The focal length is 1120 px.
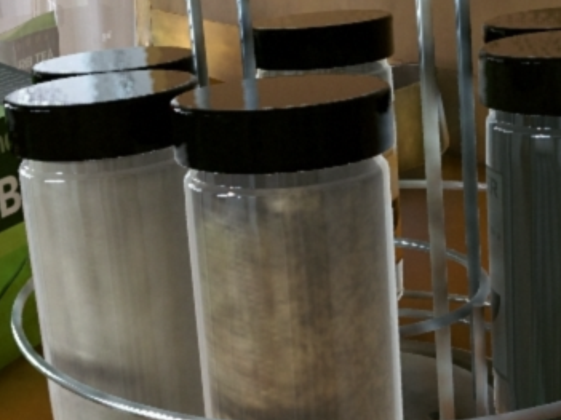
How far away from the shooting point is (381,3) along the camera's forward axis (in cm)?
62.0

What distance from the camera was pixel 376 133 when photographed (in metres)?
0.218

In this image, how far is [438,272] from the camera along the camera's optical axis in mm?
269

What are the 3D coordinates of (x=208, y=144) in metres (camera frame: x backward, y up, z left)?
(-0.214, 0.013, 0.014)

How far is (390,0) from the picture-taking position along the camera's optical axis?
611 millimetres

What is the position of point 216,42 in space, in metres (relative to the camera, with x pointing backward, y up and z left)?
(-0.845, 0.127, 0.048)

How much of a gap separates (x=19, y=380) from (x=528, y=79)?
0.201 m

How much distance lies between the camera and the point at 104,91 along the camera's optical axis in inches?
9.70

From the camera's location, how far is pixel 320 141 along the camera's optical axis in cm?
21.1

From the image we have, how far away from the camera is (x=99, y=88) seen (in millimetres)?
252

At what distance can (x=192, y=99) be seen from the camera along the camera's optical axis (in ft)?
0.745

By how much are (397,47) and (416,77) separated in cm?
3.4

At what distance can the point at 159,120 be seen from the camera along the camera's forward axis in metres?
0.239

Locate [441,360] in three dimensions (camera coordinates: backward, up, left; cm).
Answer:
(-27.6, -3.6, -3.9)
